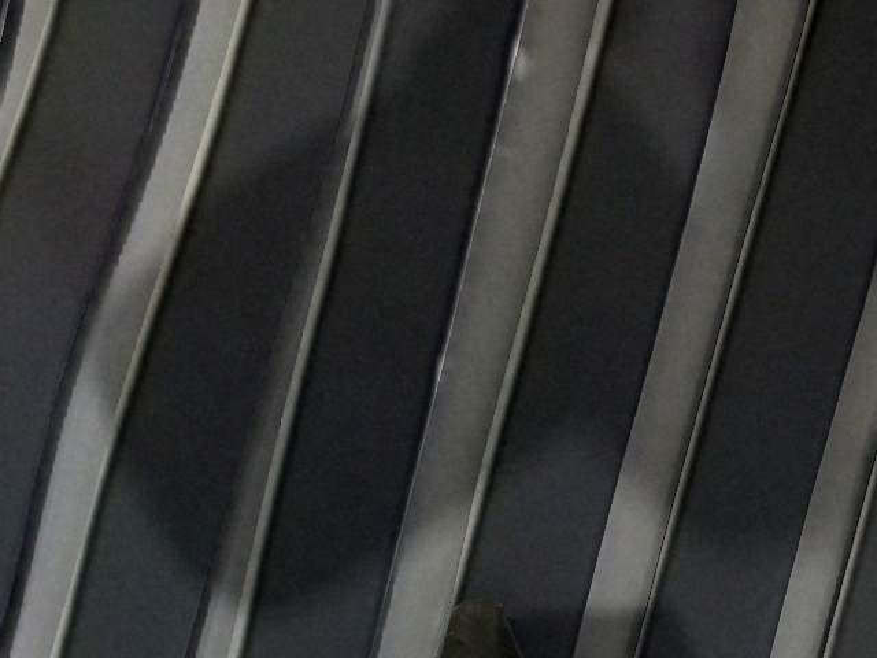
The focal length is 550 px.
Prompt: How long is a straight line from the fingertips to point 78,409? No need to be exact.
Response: 9 centimetres.

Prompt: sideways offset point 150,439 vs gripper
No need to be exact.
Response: I'd say 6 centimetres to the left.

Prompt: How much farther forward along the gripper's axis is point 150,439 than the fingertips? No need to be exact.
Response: Still 3 centimetres.

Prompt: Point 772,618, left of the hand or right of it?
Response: Easy: right.

